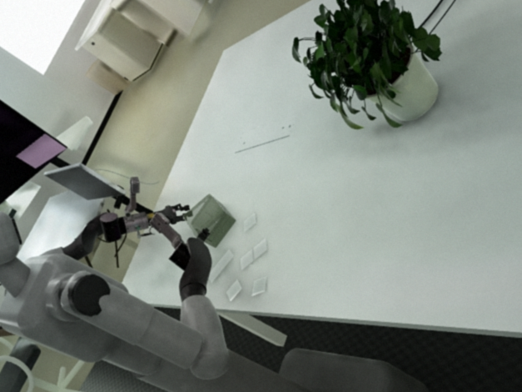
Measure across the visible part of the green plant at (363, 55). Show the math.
Real span: about 32.2 cm
Edge pixels: (320, 15), (425, 112)
Span in the image = sqrt((425 - 320)^2 + (112 - 15)^2) = 143 px
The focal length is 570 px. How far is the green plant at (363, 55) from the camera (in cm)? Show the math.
Distance from the camera = focal length * real span / span in the image = 570 * 32.2 / 143 = 128.3 cm
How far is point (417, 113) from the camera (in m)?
1.287
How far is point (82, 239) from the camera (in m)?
1.814
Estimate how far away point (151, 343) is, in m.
1.155
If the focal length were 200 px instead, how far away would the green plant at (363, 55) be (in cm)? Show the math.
Distance from the camera = focal length * real span / span in the image = 200 * 32.2 / 143 = 45.0 cm
